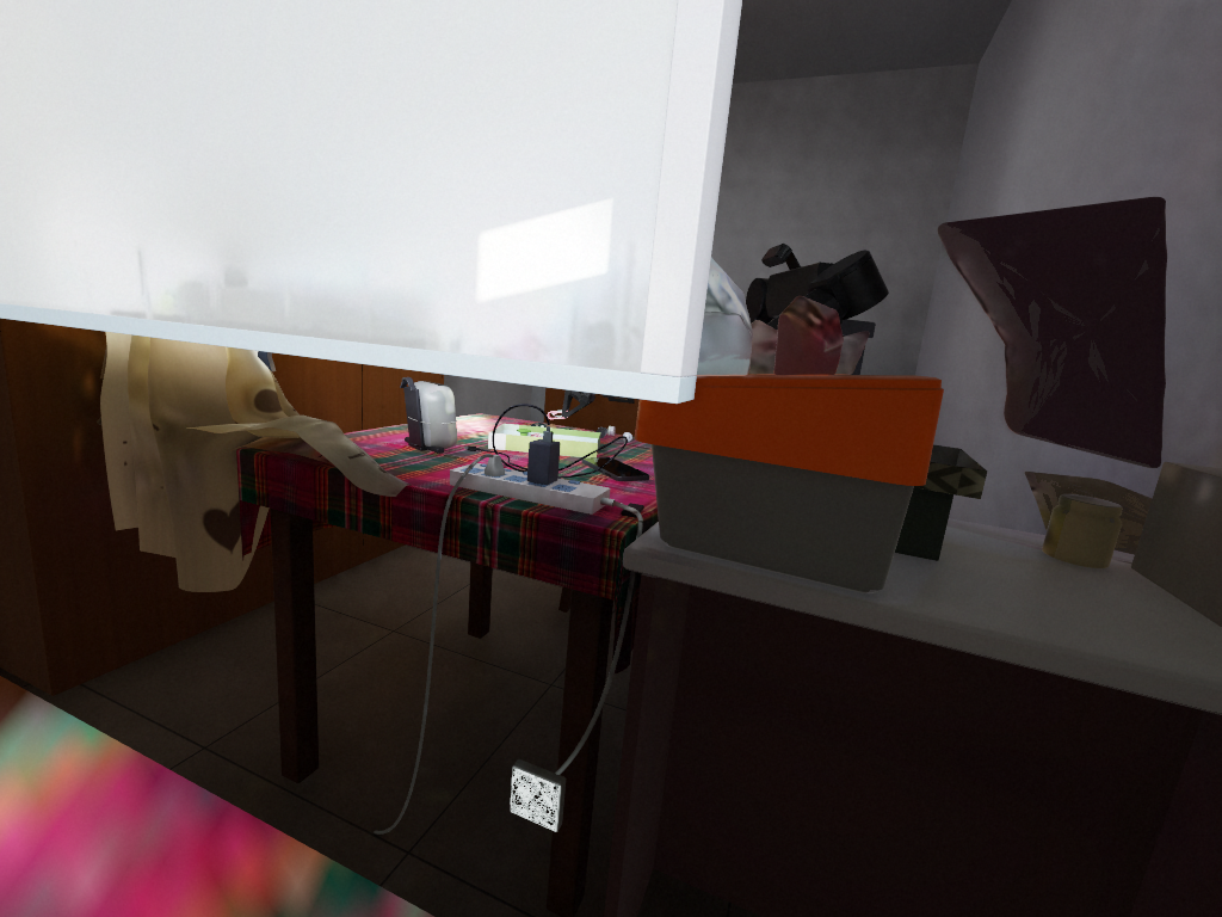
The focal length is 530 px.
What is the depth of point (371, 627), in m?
1.811
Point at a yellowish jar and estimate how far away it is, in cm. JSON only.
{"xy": [1097, 521], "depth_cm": 77.0}
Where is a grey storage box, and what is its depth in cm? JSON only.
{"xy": [835, 524], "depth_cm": 60.9}
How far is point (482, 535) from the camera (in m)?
0.835
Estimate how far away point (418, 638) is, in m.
1.773
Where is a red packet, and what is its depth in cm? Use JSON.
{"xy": [813, 327], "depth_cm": 67.3}
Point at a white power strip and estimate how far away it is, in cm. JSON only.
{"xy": [501, 486], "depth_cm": 86.5}
